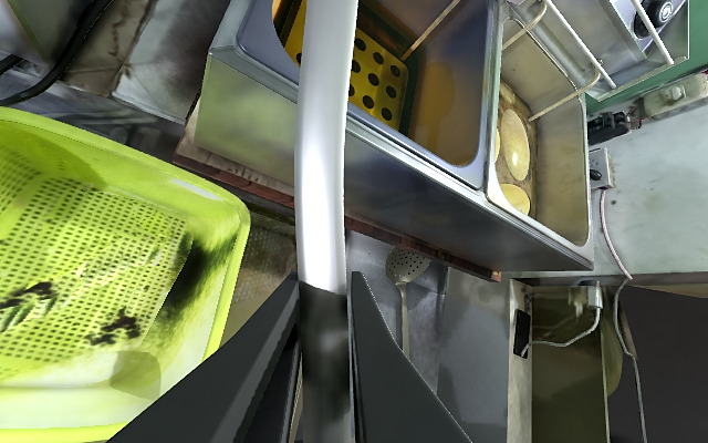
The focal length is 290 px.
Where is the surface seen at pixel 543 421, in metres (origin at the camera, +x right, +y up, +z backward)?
(0.614, -0.646, -0.934)

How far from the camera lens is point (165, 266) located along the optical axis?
0.38 meters

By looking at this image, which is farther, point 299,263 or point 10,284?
point 10,284

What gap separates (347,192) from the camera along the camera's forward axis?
35.3 centimetres

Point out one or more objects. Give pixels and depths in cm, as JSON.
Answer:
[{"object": "black power cords", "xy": [75, 47], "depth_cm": 28.3}, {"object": "steel spatula", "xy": [315, 228], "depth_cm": 7.9}]

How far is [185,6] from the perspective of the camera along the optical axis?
352 mm

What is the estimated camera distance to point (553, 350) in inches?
38.18

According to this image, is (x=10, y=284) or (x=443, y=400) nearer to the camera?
(x=10, y=284)

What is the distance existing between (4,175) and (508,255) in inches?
24.98

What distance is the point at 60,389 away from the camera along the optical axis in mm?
312

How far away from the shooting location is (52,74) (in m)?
0.27

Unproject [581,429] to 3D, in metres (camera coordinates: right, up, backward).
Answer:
(0.672, -0.613, -0.853)

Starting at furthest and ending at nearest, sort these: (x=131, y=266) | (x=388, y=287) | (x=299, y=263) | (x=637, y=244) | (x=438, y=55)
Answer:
1. (x=637, y=244)
2. (x=388, y=287)
3. (x=438, y=55)
4. (x=131, y=266)
5. (x=299, y=263)

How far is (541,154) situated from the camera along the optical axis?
554 millimetres

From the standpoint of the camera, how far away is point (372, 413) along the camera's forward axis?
40 millimetres

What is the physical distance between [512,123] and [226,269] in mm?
516

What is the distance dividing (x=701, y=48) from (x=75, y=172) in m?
1.30

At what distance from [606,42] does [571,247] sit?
0.34 m
